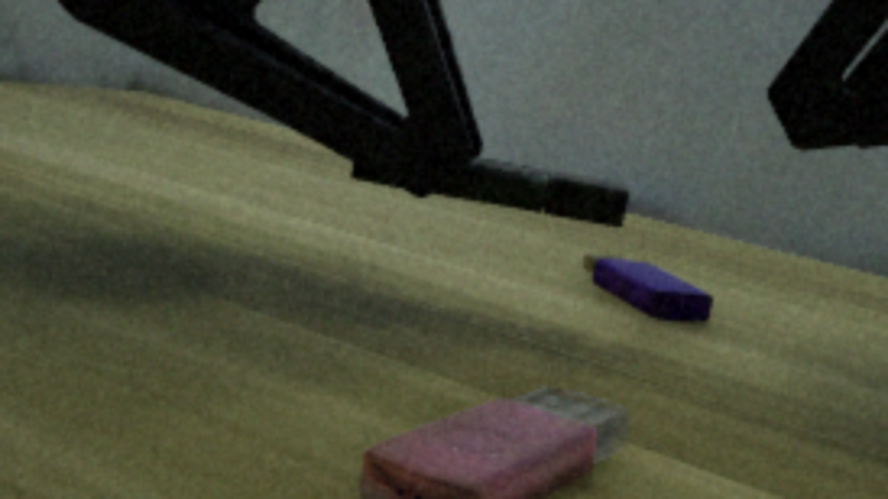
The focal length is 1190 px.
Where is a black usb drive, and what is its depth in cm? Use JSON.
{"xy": [507, 176], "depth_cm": 24.9}
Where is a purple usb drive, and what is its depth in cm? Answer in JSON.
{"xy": [666, 290], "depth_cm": 30.4}
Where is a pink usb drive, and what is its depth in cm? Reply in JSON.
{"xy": [520, 455], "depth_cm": 16.4}
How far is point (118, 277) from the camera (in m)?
0.253
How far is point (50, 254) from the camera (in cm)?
26.2
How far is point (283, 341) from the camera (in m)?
0.227
